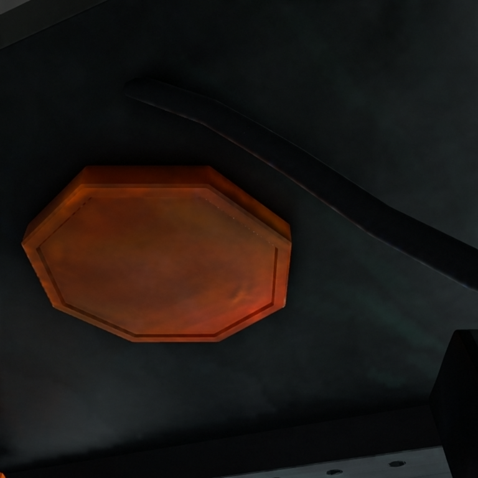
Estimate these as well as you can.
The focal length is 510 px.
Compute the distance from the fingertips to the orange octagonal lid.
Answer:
roughly 0.022 meters
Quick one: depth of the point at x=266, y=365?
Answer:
roughly 0.177 meters
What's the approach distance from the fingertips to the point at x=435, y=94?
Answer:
roughly 0.021 meters
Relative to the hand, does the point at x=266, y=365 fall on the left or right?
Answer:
right
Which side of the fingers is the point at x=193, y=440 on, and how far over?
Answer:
left: 0.015 meters
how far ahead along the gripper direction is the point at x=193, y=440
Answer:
roughly 0.055 meters
